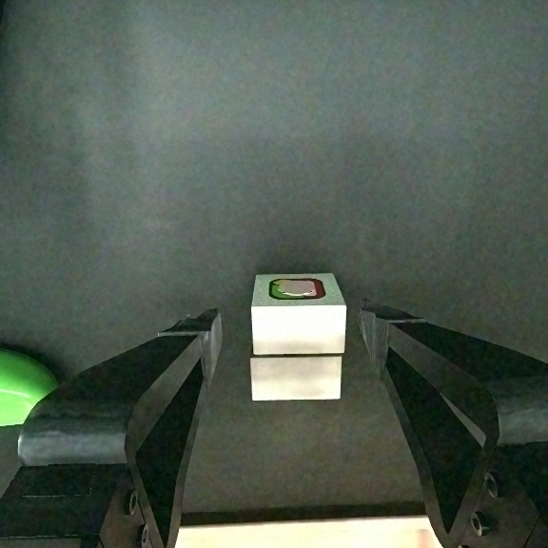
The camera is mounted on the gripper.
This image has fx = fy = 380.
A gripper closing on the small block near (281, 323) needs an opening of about 3.6 centimeters.
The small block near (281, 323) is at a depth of 14.4 centimeters.
